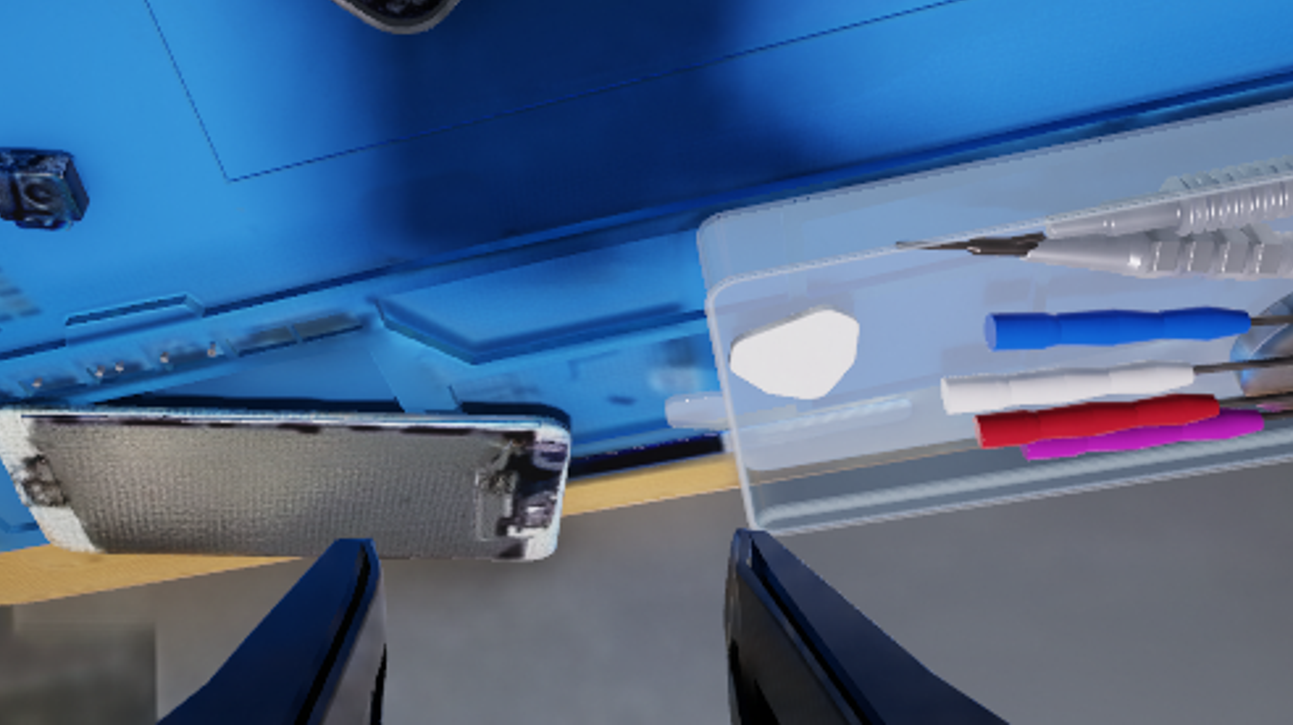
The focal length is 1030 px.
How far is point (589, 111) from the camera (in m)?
0.205
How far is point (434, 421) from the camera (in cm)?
26.6
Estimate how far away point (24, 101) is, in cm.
20.2
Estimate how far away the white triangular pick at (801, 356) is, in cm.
23.4
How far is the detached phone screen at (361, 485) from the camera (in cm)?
27.8
